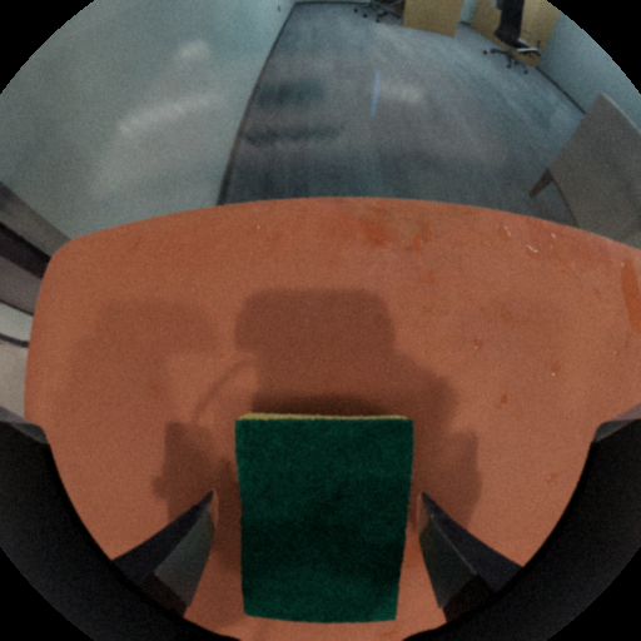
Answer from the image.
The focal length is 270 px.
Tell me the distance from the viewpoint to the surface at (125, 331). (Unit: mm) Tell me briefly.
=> Around 134 mm.
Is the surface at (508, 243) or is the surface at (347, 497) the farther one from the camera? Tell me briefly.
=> Farther: the surface at (508, 243)
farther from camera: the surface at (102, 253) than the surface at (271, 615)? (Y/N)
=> Y.
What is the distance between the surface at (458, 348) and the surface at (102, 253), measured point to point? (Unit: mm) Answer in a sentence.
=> I get 245 mm.
